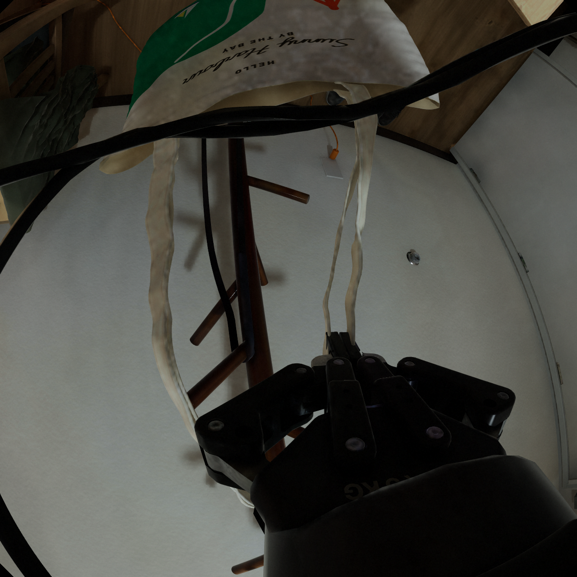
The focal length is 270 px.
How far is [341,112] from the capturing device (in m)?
0.07

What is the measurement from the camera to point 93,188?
65.7 cm

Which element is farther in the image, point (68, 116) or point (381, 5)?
point (68, 116)

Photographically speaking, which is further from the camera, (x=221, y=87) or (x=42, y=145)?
(x=42, y=145)

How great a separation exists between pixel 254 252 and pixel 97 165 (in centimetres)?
73.4

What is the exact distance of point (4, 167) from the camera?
27.1 centimetres

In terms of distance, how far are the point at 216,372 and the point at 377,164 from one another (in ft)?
3.80

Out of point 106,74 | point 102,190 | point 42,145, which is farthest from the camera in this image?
point 106,74

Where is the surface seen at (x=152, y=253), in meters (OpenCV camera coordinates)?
(-0.094, -0.025, 0.173)

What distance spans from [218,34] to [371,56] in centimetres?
18.6

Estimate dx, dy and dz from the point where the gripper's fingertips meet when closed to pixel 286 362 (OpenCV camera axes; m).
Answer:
(-0.035, 0.134, 0.452)

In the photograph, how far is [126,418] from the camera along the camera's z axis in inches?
18.16

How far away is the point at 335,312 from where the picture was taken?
71.6 centimetres

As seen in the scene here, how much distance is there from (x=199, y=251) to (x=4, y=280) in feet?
1.94

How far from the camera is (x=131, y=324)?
1.801 feet

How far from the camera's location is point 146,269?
0.61m

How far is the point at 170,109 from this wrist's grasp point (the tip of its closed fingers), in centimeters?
27.7

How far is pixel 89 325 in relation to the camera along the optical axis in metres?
0.51

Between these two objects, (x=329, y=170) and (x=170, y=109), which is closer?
(x=170, y=109)

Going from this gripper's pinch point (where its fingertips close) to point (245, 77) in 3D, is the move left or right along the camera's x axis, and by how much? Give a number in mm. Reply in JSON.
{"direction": "left", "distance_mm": 69}

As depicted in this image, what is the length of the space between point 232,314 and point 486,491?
0.38 m

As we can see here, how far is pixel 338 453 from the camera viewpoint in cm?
6.4

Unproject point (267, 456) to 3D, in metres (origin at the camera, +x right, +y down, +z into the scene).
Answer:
(-0.026, 0.212, 0.300)

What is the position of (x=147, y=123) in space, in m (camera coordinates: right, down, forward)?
(-0.150, -0.175, 0.228)

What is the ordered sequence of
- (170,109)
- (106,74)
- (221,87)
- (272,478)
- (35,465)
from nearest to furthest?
(272,478), (221,87), (170,109), (35,465), (106,74)

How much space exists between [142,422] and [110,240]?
459 mm

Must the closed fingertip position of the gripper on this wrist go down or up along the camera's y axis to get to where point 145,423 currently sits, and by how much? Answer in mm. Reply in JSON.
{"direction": "down", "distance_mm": 244}
